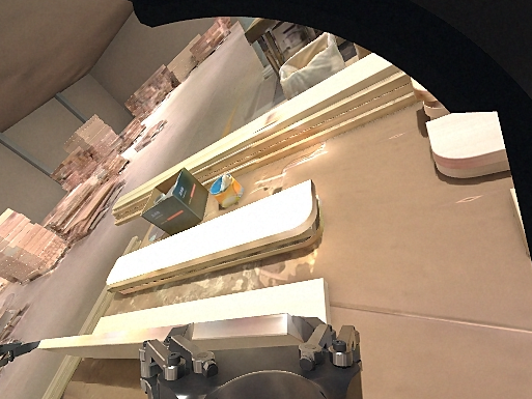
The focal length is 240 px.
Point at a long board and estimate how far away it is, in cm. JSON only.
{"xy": [406, 102], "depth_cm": 45.1}
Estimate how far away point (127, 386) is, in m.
0.47
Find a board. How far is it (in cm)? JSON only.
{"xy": [201, 248], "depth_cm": 49.0}
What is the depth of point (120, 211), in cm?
111.8
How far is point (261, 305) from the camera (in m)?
0.36
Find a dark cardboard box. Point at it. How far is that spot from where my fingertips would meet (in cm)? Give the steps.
Where the fingertips would meet: at (243, 321), depth ≈ 22.6 cm
Dark cardboard box: at (193, 193), depth ≈ 69.5 cm
Forward = object depth − fingertip depth = 69.5 − 22.6 = 46.9 cm
Right of the fingertips ≈ -12.3 cm
Down from the fingertips ≈ -19.0 cm
Total distance = √(forward² + right² + down²) = √(46.9² + (-12.3)² + (-19.0)²) = 52.1 cm
